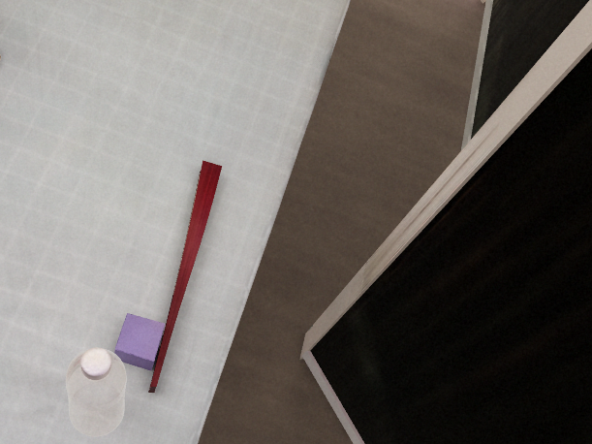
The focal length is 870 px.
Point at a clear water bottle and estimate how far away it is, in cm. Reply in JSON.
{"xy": [106, 408], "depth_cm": 96.5}
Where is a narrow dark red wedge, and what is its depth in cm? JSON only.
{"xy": [194, 237], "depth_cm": 118.8}
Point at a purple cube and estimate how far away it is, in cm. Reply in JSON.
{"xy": [130, 350], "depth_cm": 109.6}
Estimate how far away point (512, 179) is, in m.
1.058
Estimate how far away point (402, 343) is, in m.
1.504
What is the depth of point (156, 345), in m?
1.106
